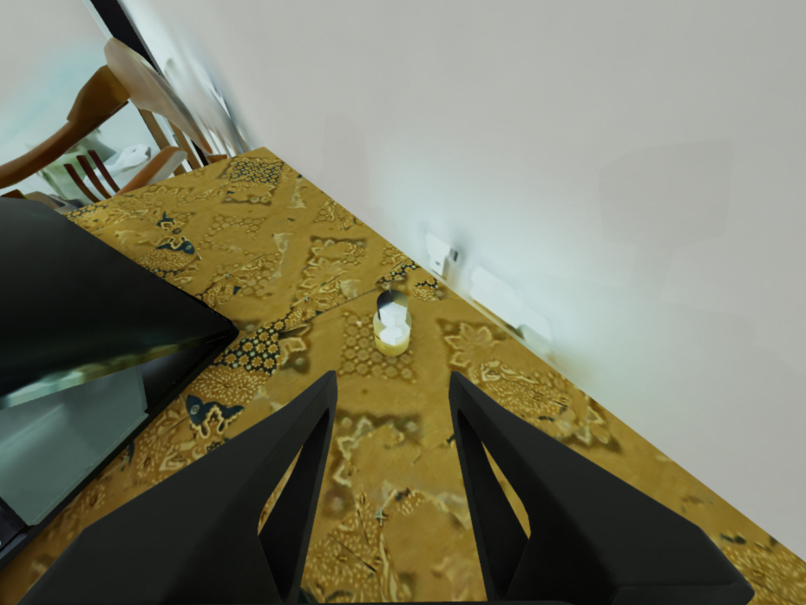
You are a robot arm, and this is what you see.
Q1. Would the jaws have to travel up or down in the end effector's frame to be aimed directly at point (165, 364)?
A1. Down

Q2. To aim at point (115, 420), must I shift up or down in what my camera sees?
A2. Down

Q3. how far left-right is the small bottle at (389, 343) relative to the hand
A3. 0.4 cm left

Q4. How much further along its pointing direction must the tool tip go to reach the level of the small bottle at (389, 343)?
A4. Approx. 9.6 cm

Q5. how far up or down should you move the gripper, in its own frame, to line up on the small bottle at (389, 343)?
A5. 4.5 cm down

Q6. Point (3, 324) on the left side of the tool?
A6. Yes

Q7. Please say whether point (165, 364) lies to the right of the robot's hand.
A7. No

